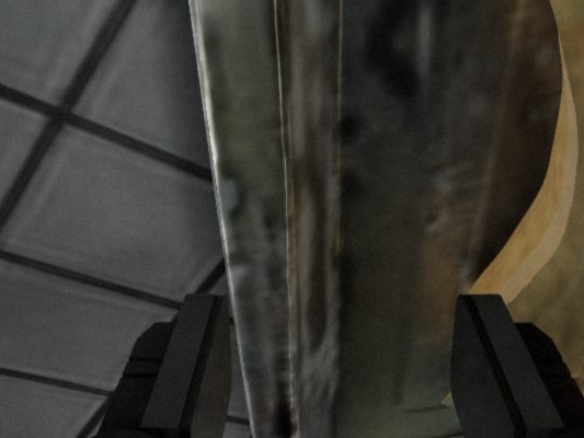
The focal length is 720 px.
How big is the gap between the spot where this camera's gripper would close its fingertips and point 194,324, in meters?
0.028

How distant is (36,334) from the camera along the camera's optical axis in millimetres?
171

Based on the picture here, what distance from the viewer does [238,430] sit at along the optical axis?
0.215 m

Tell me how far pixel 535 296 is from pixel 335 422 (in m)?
0.085

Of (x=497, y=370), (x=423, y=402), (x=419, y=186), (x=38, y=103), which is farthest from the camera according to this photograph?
(x=423, y=402)

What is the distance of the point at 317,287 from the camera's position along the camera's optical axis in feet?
0.526

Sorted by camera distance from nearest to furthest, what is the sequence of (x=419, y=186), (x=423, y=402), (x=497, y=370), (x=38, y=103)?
(x=497, y=370) → (x=38, y=103) → (x=419, y=186) → (x=423, y=402)

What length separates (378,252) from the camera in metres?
0.165

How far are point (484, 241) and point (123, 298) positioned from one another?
0.085 m

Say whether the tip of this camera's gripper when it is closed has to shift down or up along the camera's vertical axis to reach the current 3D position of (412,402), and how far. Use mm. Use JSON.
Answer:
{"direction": "down", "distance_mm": 30}

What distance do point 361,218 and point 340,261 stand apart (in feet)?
0.044

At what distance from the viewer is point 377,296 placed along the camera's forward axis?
0.175 meters

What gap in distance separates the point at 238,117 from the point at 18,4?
3.9 centimetres

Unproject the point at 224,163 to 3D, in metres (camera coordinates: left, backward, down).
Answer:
(0.012, -0.123, -0.009)

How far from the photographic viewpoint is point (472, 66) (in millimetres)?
133

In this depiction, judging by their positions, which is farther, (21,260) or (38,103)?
(21,260)

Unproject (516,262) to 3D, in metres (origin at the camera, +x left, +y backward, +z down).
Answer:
(-0.049, -0.157, 0.009)

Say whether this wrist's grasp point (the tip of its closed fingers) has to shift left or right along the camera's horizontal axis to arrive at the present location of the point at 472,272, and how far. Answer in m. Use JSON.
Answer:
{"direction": "right", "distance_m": 0.035}

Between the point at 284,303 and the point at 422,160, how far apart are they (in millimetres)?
41

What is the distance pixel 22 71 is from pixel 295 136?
48mm

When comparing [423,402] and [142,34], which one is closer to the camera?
[142,34]

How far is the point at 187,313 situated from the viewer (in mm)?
120

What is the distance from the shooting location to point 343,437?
0.719 ft

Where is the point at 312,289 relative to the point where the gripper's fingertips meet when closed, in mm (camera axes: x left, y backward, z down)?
(4, -31, -8)

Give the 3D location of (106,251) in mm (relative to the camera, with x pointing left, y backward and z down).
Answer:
(40, -157, 7)

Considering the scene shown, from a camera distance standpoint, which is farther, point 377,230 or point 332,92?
point 377,230

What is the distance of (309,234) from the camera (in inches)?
5.72
